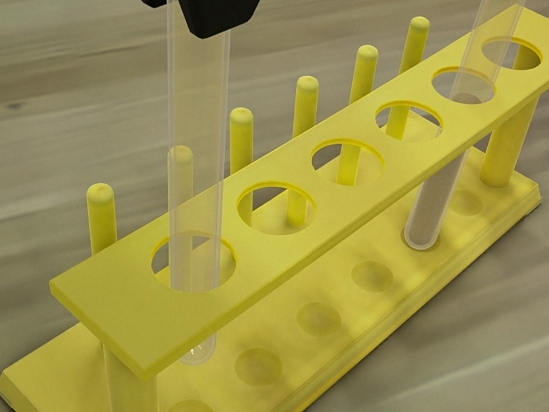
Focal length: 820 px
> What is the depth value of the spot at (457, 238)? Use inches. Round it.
13in
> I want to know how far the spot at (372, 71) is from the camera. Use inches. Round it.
12in
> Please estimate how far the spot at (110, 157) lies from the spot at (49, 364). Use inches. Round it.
5in
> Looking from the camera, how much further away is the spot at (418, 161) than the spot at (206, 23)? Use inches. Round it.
4in
